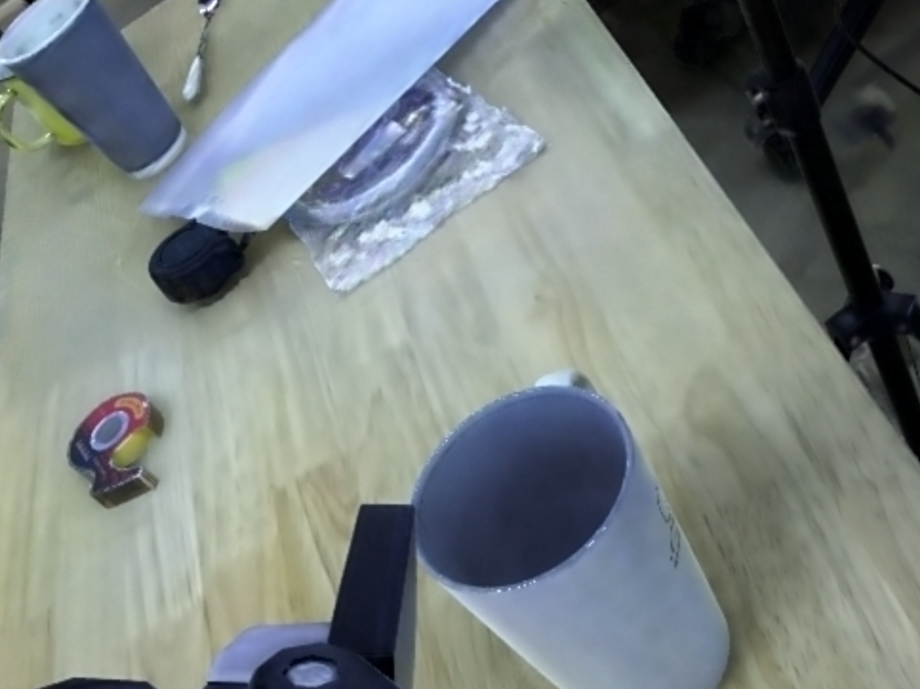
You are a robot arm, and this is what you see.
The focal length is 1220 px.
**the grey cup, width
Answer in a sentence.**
It measures about 7.4 cm.

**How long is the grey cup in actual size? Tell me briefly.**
Looks like 15.5 cm.

